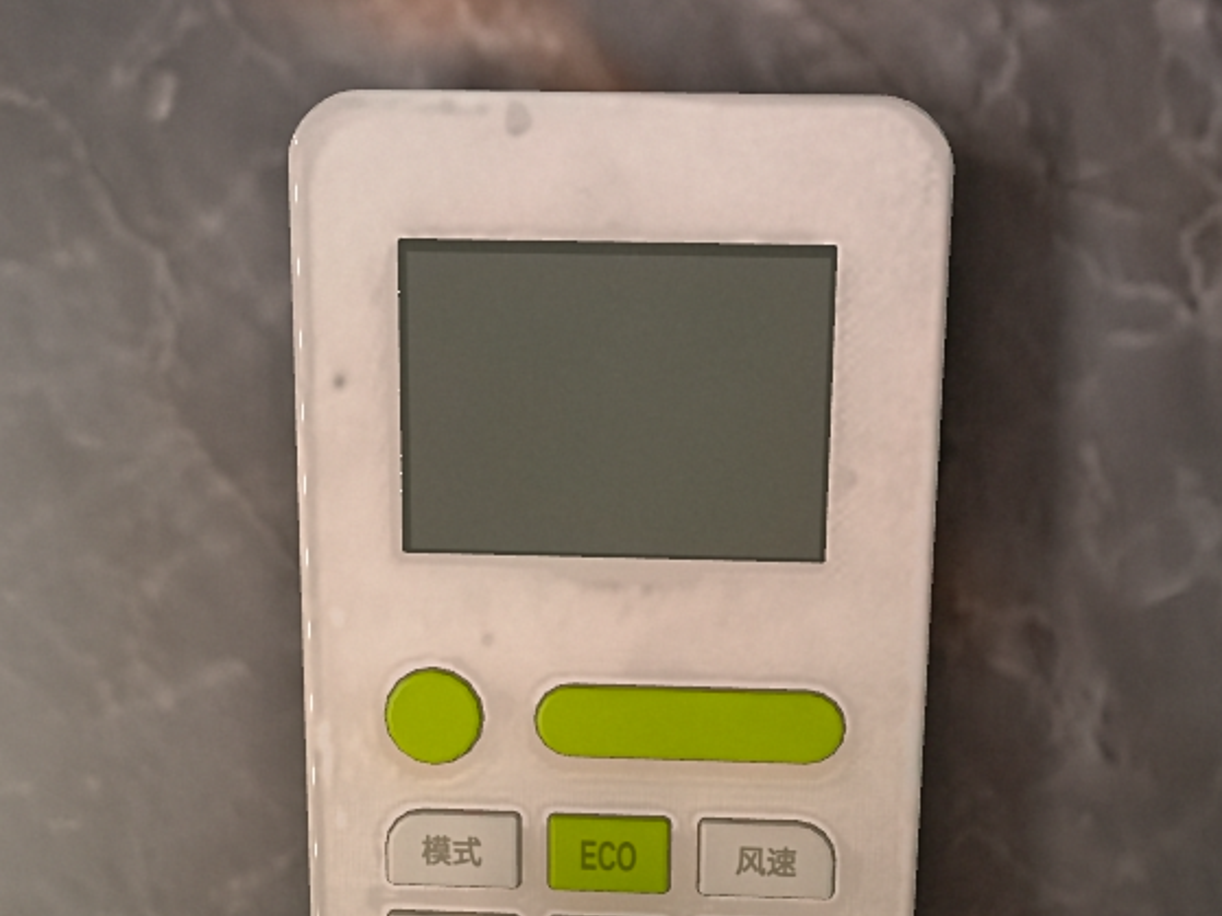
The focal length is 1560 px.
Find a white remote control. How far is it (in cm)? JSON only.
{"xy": [685, 455], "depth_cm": 13.2}
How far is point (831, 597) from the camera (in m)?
0.133
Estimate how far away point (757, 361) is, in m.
0.130
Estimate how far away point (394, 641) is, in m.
0.136
